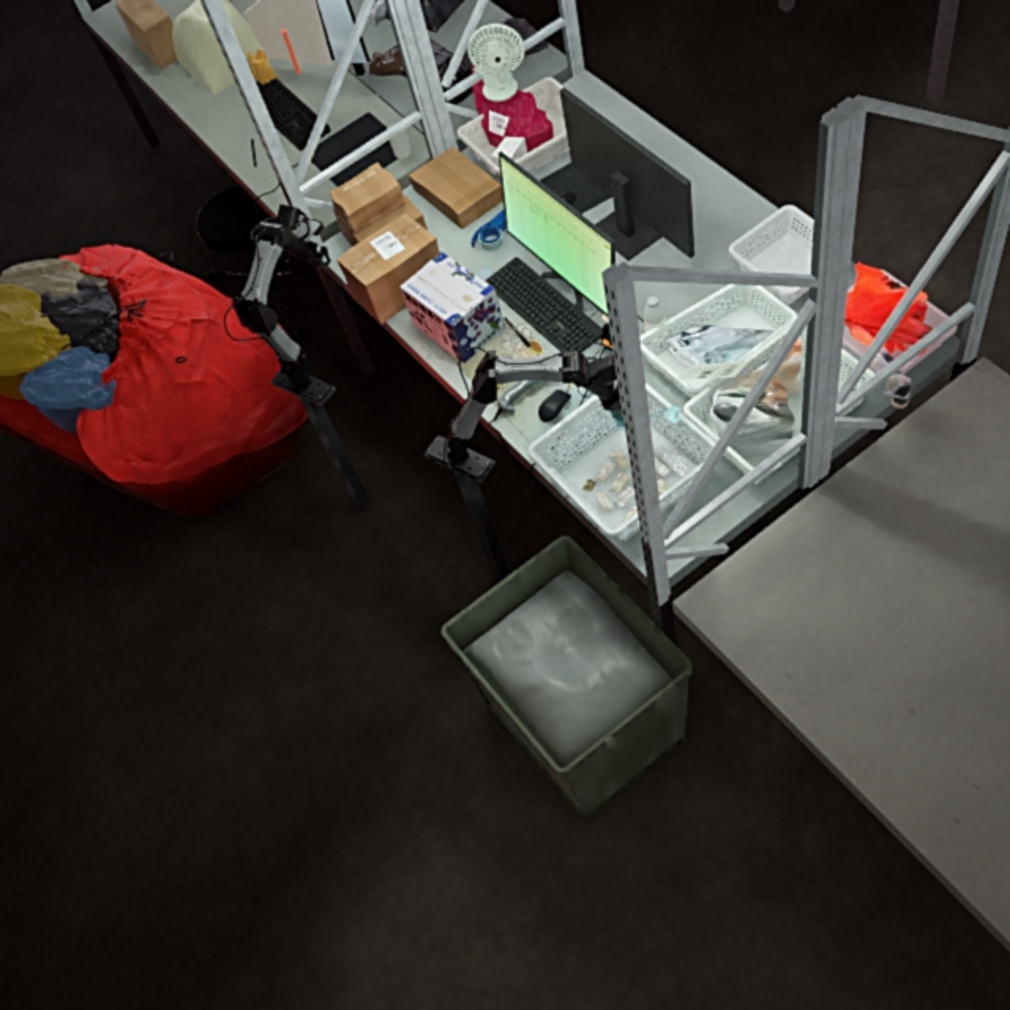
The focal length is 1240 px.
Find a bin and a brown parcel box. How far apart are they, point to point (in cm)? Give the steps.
Bin: at (650, 747), depth ≈ 377.1 cm
Brown parcel box: at (469, 182), depth ≈ 421.7 cm
Gap in the image plane ≈ 192.3 cm
Depth gap = 421.7 − 377.1 = 44.6 cm
Straight-line distance = √(gap in the image plane² + depth gap²) = √(192.3² + 44.6²) = 197.4 cm
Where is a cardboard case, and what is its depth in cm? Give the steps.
Position in the image: (450, 322)
Edge pixels: (419, 271), (489, 342)
Apparent size = √((489 − 419)² + (342 − 271)²) = 100 px
Physical size ≈ 31.1 cm
Depth = focal length × physical size / apparent size = 1240 × 31.1 / 100 = 385.6 cm
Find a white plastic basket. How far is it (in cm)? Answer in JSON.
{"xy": [586, 469], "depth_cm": 362.4}
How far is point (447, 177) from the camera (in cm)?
424.7
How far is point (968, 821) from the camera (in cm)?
293.4
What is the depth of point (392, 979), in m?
3.69
